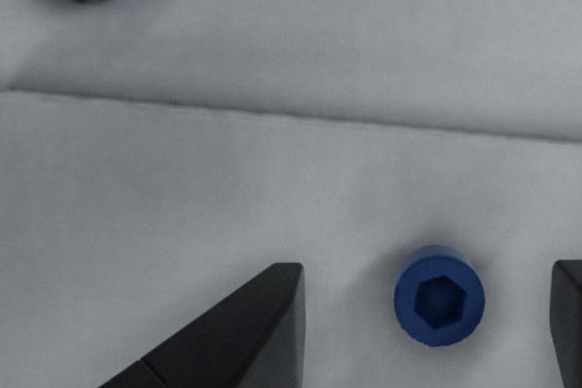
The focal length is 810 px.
Determine the left-right offset of the spot at pixel 529,1 from the fingertips.
[a] right 2 cm
[b] left 2 cm
[a] right 2 cm
What's the along-axis gap between the gripper tips and the spot at pixel 529,1?
[a] 4 cm
[b] 8 cm
[a] 4 cm
